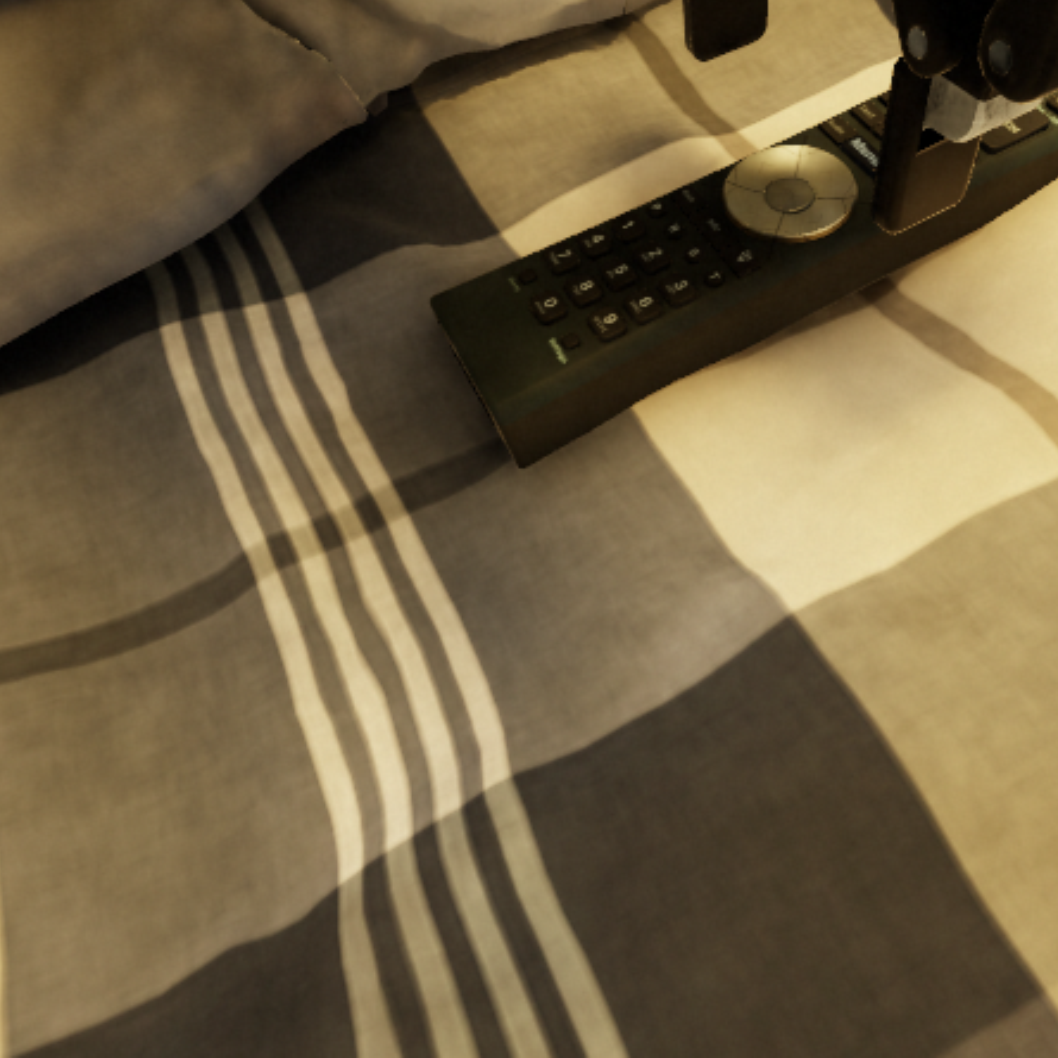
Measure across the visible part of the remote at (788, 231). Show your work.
Actual size ≈ 4.6 cm
Edge pixels: (748, 155), (828, 306)
Size in the image = √((828 − 748)² + (306 − 155)²) = 171 px
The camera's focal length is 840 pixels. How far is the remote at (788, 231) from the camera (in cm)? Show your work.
Distance = focal length × actual size / size in the image = 840 × 4.6 / 171 = 22.6 cm
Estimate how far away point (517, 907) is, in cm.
14.2
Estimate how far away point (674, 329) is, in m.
0.201
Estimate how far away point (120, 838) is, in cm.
16.7
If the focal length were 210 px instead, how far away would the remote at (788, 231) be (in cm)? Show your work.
Distance = focal length × actual size / size in the image = 210 × 4.6 / 171 = 5.6 cm
